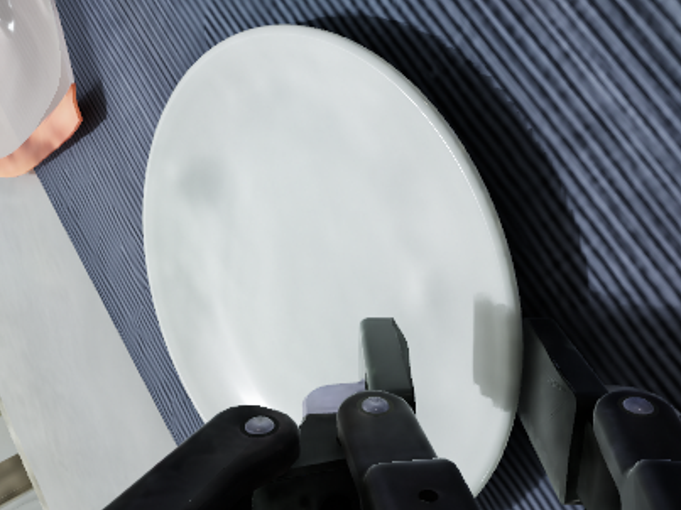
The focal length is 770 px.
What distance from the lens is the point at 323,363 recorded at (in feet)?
0.709

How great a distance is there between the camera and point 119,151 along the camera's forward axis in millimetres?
277

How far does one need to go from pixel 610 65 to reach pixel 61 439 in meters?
0.329

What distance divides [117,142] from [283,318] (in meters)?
0.102

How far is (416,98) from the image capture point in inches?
6.38

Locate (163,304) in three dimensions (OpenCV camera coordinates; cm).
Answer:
(-5.9, 1.7, 25.3)

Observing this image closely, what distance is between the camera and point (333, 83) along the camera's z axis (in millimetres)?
183

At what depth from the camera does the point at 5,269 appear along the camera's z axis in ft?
1.260

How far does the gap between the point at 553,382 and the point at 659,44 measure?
63 millimetres

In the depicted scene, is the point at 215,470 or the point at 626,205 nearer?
the point at 215,470

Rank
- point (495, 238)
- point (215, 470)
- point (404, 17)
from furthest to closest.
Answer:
point (404, 17)
point (495, 238)
point (215, 470)

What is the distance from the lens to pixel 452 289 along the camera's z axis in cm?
17.6

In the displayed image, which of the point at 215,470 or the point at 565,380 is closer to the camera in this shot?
the point at 215,470

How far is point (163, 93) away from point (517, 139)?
0.432 feet

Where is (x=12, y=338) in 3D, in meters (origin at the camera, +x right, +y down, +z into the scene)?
(-0.173, 0.044, 0.398)

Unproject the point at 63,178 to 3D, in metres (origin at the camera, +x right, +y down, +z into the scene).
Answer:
(-0.114, -0.032, 0.312)

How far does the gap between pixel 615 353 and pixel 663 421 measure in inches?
1.62

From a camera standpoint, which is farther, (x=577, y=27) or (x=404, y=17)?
(x=404, y=17)

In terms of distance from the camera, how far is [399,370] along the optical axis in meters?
0.138

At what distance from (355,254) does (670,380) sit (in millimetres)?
79

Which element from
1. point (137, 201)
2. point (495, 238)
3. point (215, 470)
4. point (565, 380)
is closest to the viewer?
point (215, 470)

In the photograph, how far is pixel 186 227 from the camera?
9.54 inches

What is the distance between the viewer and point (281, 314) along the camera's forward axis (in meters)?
0.224
